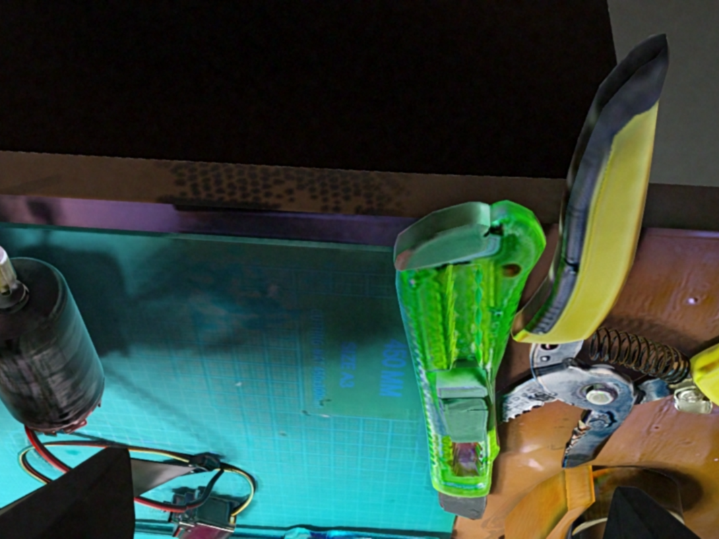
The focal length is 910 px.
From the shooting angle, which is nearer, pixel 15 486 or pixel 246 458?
pixel 246 458

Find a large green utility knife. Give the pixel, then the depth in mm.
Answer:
(455, 331), 251 mm

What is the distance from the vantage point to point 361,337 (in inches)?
10.44

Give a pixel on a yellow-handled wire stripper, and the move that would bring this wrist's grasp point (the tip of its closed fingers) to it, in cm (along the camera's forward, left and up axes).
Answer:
(591, 281), offset (10.5, -5.5, 2.7)

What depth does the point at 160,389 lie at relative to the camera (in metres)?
0.298

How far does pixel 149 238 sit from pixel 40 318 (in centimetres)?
3.4

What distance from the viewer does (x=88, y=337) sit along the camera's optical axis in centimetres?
25.5

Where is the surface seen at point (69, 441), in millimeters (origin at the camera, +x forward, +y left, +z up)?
(327, 105, -62)

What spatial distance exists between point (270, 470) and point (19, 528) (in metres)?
0.262

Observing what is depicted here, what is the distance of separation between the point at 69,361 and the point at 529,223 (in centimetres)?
12.6

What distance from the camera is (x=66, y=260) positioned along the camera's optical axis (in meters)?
0.244

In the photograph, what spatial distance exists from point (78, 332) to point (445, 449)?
0.120 metres

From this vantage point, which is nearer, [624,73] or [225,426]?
[624,73]

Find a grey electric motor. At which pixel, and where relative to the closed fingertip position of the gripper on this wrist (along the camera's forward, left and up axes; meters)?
(48, 368), offset (0.122, 0.083, 0.004)

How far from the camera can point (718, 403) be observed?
0.262m

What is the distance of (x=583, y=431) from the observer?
287 millimetres

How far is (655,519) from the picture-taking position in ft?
0.330

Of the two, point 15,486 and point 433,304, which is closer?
point 433,304

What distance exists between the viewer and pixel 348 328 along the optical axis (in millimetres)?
262

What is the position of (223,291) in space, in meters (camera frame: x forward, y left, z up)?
(0.251, 0.038, -0.006)
